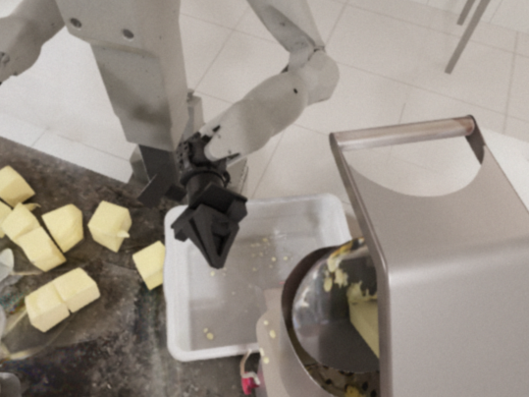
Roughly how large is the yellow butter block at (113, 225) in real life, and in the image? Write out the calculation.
True size ≈ 10.2 cm
Endpoints: (93, 214), (129, 234)
Apparent size = √((129 − 93)² + (234 − 214)²) = 41 px
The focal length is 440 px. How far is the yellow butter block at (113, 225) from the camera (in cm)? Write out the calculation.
Distance from the camera = focal length × true size / apparent size = 440 × 10.2 / 41 = 109.5 cm
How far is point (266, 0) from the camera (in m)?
0.896
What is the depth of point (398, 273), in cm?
29.0
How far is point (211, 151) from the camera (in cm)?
69.0
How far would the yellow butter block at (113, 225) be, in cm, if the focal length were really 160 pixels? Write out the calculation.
Distance from the camera = focal length × true size / apparent size = 160 × 10.2 / 41 = 39.8 cm
